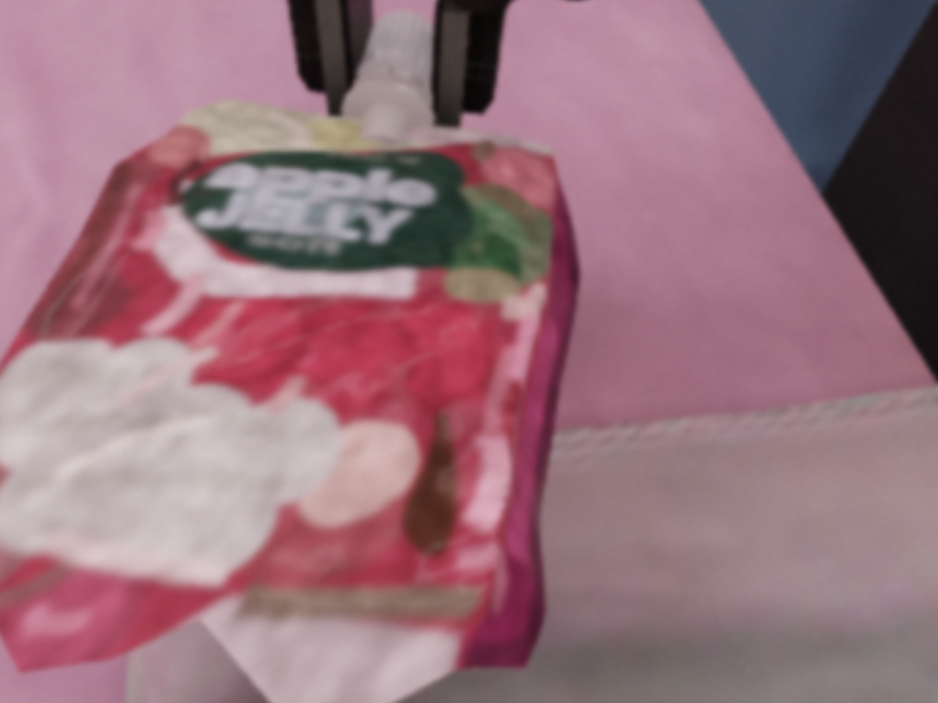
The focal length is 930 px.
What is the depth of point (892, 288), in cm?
44.1
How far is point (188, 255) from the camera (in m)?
0.161
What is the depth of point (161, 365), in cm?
14.9
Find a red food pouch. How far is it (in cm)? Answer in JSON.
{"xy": [263, 398], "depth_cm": 14.3}
